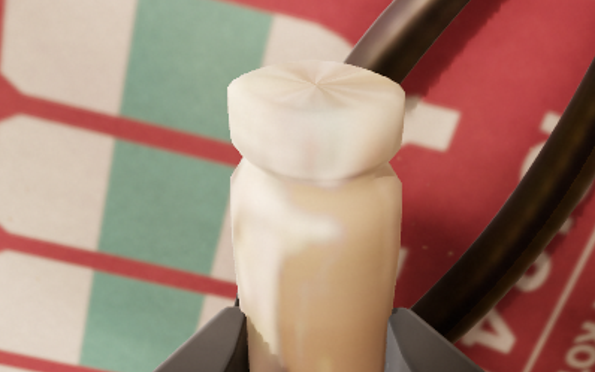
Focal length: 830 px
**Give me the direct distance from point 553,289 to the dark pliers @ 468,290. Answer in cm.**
2.2 cm

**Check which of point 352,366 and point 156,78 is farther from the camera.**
Point 156,78

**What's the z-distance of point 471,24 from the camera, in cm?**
13.4 cm

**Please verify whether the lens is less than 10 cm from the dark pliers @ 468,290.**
No

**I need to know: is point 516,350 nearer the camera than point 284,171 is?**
No

